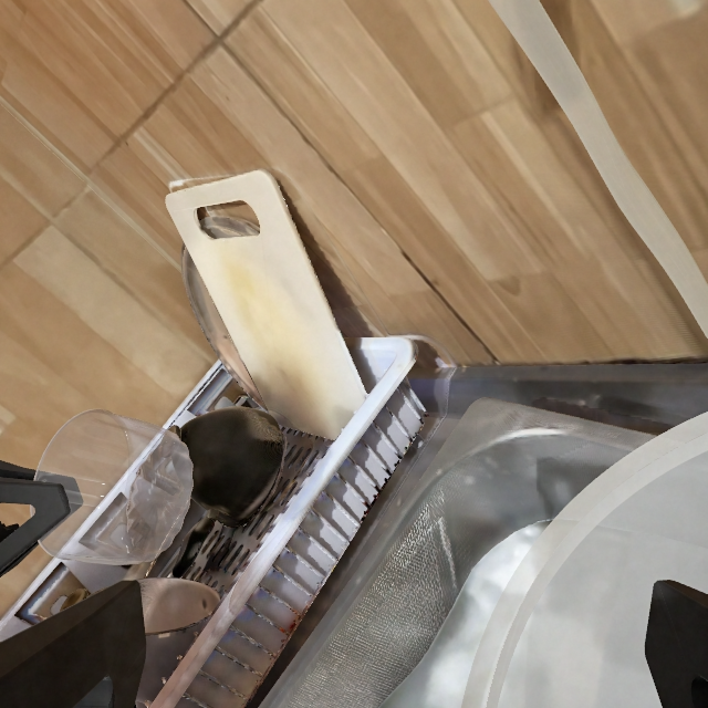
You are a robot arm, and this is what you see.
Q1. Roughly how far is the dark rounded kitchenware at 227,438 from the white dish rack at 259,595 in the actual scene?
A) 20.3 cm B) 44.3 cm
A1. A

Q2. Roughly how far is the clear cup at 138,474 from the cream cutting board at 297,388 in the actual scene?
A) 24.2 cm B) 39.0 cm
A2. B

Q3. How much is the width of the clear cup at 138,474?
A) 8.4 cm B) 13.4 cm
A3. A

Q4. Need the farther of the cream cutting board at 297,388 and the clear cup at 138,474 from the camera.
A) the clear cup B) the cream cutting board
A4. B

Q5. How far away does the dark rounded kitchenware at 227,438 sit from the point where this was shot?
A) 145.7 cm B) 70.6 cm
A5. B

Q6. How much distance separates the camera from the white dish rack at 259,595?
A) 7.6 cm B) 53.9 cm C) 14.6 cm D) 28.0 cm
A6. B

